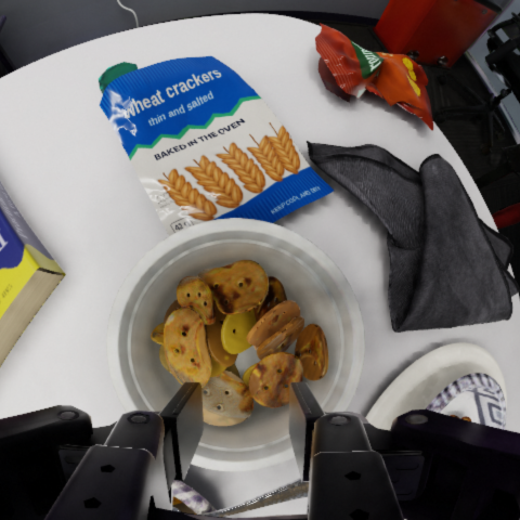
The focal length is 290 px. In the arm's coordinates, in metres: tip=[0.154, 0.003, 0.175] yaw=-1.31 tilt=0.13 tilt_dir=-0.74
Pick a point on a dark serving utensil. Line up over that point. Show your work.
Dark serving utensil: pixel (300, 491)
Where the gripper would land: (233, 359)
Gap right in the image ~ 0.039 m
Gap up in the image ~ -0.085 m
Image right, in the arm's axes = (cos(yaw), sin(yaw)) = (cos(-1.31), sin(-1.31)) = (0.258, -0.966)
Image up, in the arm's axes = (-sin(yaw), cos(yaw)) = (0.966, 0.258)
Move = gap right * image right + gap up * image up = 0.039 * (0.258, -0.966) + (-0.085) * (0.966, 0.258) = (-0.072, -0.060) m
Target = tip + move = (0.154, 0.003) + (-0.072, -0.060) = (0.082, -0.057) m
Length of the move = sqrt((-0.072)**2 + (-0.060)**2) = 0.094 m
Lined up to begin with (within 0.02 m)? 0.094 >= 0.02, so no
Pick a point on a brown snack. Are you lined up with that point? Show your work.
Brown snack: pixel (199, 368)
Where the gripper would land: (233, 359)
Gap right in the image ~ -0.023 m
Gap up in the image ~ -0.002 m
Image right, in the arm's axes = (cos(yaw), sin(yaw)) = (cos(-1.31), sin(-1.31)) = (0.258, -0.966)
Image up, in the arm's axes = (-sin(yaw), cos(yaw)) = (0.966, 0.258)
Move = gap right * image right + gap up * image up = -0.023 * (0.258, -0.966) + (-0.002) * (0.966, 0.258) = (-0.008, 0.022) m
Target = tip + move = (0.154, 0.003) + (-0.008, 0.022) = (0.146, 0.025) m
Length of the move = sqrt((-0.008)**2 + 0.022**2) = 0.023 m
Lined up (within 0.02 m)? 0.023 >= 0.02, so no
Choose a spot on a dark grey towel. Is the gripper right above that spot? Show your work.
Dark grey towel: pixel (446, 263)
Where the gripper would land: (233, 359)
Gap right in the image ~ 0.178 m
Gap up in the image ~ 0.070 m
Image right, in the arm's axes = (cos(yaw), sin(yaw)) = (cos(-1.31), sin(-1.31)) = (0.258, -0.966)
Image up, in the arm's axes = (-sin(yaw), cos(yaw)) = (0.966, 0.258)
Move = gap right * image right + gap up * image up = 0.178 * (0.258, -0.966) + 0.070 * (0.966, 0.258) = (0.114, -0.154) m
Target = tip + move = (0.154, 0.003) + (0.114, -0.154) = (0.268, -0.151) m
Length of the move = sqrt(0.114**2 + (-0.154)**2) = 0.192 m
Lined up (within 0.02 m)? 0.192 >= 0.02, so no
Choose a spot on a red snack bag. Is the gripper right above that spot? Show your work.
Red snack bag: pixel (400, 75)
Where the gripper would land: (233, 359)
Gap right in the image ~ 0.162 m
Gap up in the image ~ 0.263 m
Image right, in the arm's axes = (cos(yaw), sin(yaw)) = (cos(-1.31), sin(-1.31)) = (0.258, -0.966)
Image up, in the arm's axes = (-sin(yaw), cos(yaw)) = (0.966, 0.258)
Move = gap right * image right + gap up * image up = 0.162 * (0.258, -0.966) + 0.263 * (0.966, 0.258) = (0.296, -0.089) m
Target = tip + move = (0.154, 0.003) + (0.296, -0.089) = (0.450, -0.086) m
Length of the move = sqrt(0.296**2 + (-0.089)**2) = 0.309 m
Lined up (within 0.02 m)? 0.309 >= 0.02, so no
